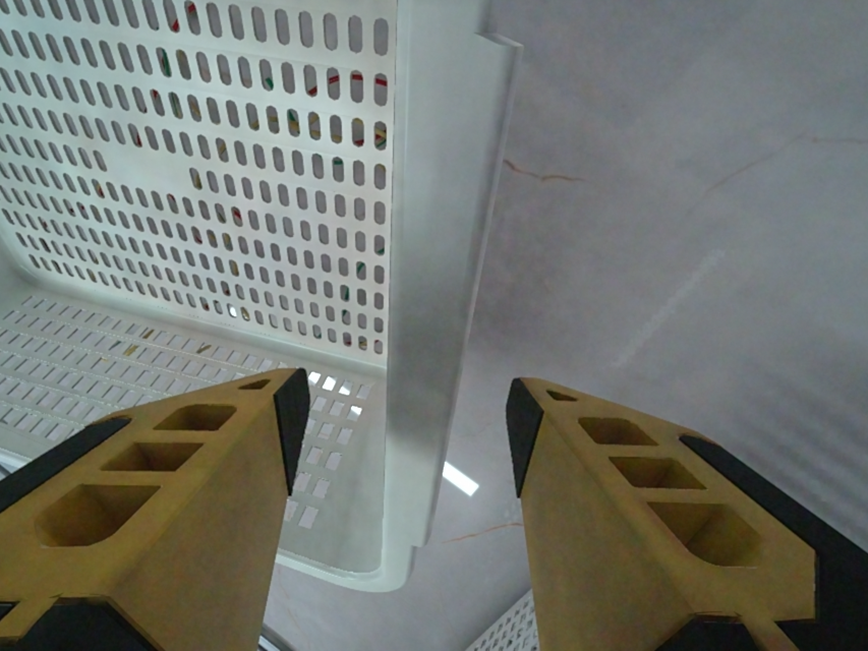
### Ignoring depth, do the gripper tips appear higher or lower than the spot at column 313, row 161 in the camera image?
Lower.

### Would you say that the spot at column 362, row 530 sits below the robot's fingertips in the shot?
Yes.

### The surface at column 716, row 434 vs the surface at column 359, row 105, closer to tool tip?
The surface at column 359, row 105.

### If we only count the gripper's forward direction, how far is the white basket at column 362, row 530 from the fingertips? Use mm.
18 mm.

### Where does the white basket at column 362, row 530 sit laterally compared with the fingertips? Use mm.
Left: 23 mm.

